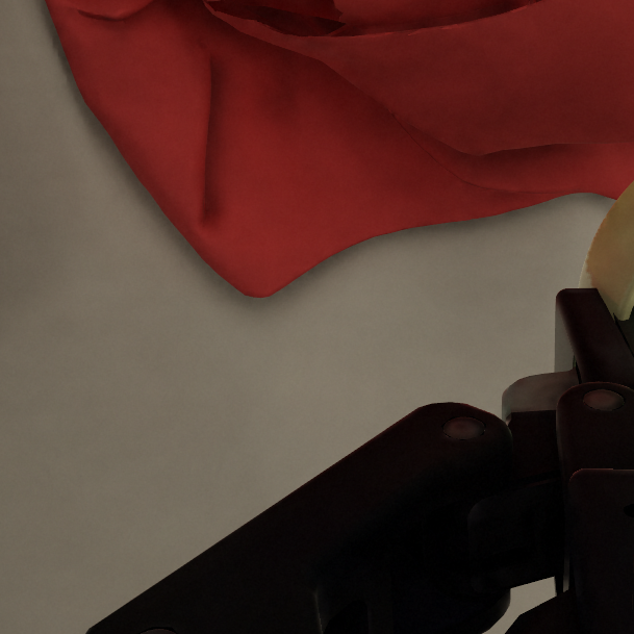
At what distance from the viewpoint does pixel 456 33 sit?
225 mm

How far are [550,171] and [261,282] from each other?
0.093 meters

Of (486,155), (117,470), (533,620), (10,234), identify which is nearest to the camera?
(533,620)

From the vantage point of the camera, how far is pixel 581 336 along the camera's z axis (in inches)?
5.72

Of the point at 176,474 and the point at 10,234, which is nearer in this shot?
the point at 10,234

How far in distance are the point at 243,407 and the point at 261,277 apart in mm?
55

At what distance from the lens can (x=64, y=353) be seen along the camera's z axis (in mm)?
324

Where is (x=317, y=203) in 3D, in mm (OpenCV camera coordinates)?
(0, -36, 306)

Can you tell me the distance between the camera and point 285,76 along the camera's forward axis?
0.978ft

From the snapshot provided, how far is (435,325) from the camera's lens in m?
0.327

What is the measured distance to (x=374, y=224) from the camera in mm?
309

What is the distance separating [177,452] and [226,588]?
24.5 cm

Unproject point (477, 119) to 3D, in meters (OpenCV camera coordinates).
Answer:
(0.040, -0.050, 0.244)

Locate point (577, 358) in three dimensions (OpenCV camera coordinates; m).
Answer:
(0.038, 0.006, 0.142)

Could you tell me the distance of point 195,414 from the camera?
1.091 ft

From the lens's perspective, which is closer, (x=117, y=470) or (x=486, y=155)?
(x=486, y=155)

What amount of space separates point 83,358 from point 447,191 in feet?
0.426

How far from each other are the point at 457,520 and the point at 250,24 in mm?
173

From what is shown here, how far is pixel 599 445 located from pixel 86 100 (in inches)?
8.06

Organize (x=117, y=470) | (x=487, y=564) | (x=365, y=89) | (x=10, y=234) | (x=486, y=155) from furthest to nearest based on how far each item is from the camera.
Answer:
(x=117, y=470), (x=10, y=234), (x=486, y=155), (x=365, y=89), (x=487, y=564)

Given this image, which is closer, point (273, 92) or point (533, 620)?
point (533, 620)

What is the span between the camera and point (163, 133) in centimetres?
27.4

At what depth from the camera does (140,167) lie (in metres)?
0.281
